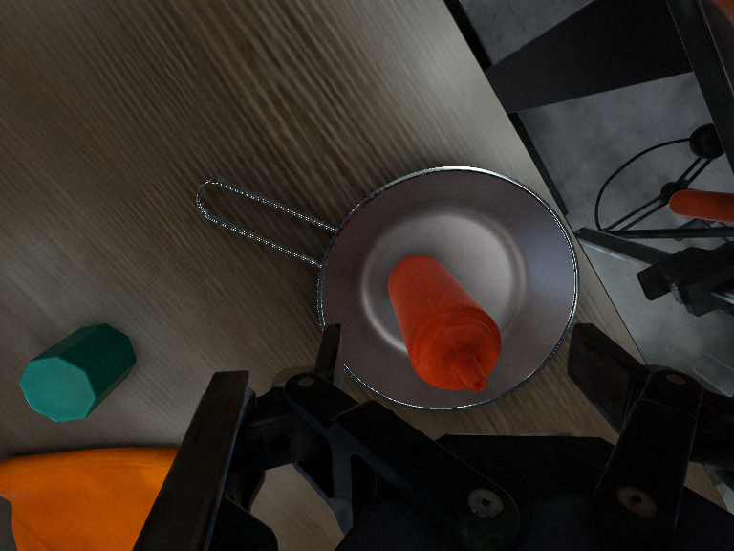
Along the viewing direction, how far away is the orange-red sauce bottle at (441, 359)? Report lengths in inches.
Approximately 5.9 inches.
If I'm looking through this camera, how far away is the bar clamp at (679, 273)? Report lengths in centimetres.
Approximately 25.9 centimetres.
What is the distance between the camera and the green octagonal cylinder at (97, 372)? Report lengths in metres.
Depth: 0.222 metres.
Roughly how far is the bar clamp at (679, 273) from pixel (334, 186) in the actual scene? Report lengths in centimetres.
About 21.9 centimetres, straight-line.
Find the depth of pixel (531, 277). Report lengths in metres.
Somewhere near 0.234 metres.
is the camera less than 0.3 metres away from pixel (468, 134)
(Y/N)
Y
